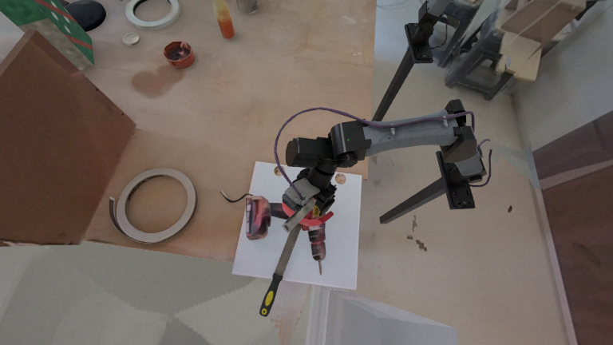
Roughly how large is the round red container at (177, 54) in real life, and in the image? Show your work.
Real span: about 11.8 cm
Edges: (172, 40), (185, 68)
Span in pixels = sqrt((185 - 172)^2 + (68 - 40)^2) = 31 px
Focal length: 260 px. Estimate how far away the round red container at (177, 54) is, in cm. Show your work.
Distance from the camera = focal length * real span / span in pixels = 260 * 11.8 / 31 = 99.0 cm
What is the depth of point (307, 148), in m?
0.535
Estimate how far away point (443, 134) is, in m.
0.501
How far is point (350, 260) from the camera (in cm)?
76.1
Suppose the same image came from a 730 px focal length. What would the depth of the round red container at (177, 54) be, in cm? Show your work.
Distance from the camera = focal length * real span / span in pixels = 730 * 11.8 / 31 = 277.9 cm
